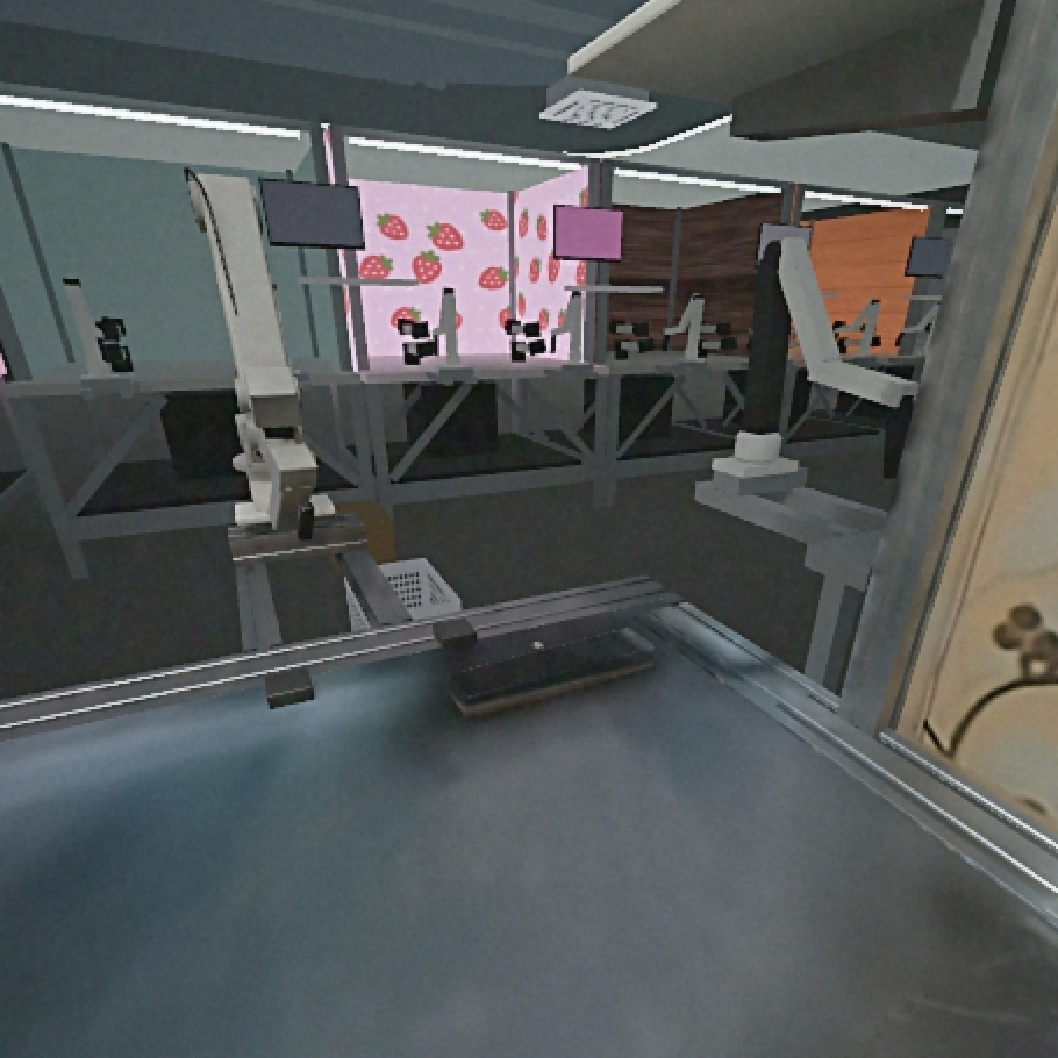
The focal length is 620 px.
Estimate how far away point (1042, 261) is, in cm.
29.0
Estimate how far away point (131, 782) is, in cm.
35.9
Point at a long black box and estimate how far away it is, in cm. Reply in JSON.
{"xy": [466, 687], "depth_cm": 41.5}
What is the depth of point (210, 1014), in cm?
24.1
